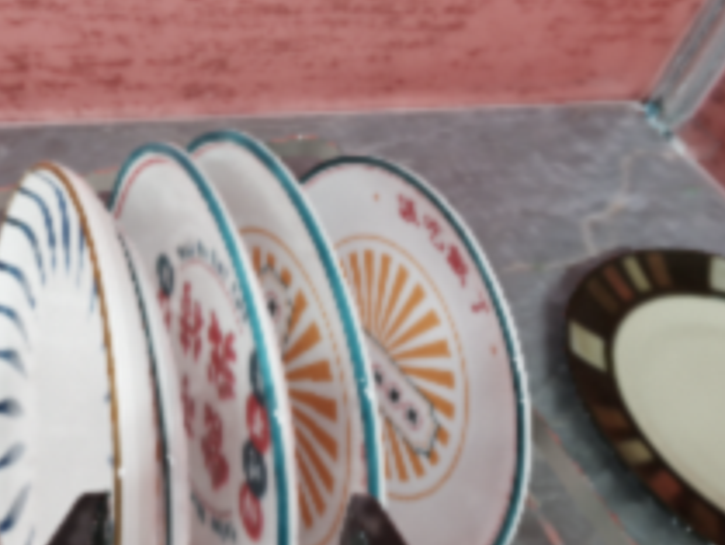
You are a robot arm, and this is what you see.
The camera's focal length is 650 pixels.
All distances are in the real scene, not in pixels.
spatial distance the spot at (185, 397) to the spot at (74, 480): 6 centimetres
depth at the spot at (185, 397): 27 centimetres
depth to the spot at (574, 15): 61 centimetres
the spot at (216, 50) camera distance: 52 centimetres
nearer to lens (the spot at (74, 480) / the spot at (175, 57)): the spot at (74, 480)
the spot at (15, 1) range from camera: 43 centimetres
